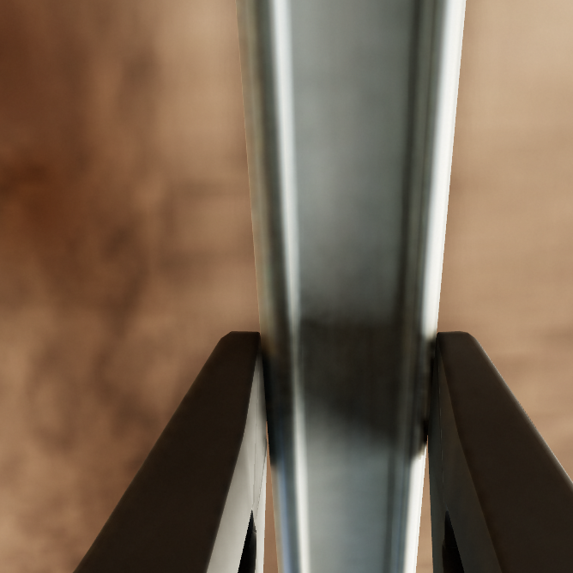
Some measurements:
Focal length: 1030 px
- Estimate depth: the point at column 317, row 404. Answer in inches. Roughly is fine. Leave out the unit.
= 4
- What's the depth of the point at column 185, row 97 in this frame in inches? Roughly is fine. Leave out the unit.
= 3
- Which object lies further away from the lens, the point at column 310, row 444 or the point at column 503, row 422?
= point at column 310, row 444
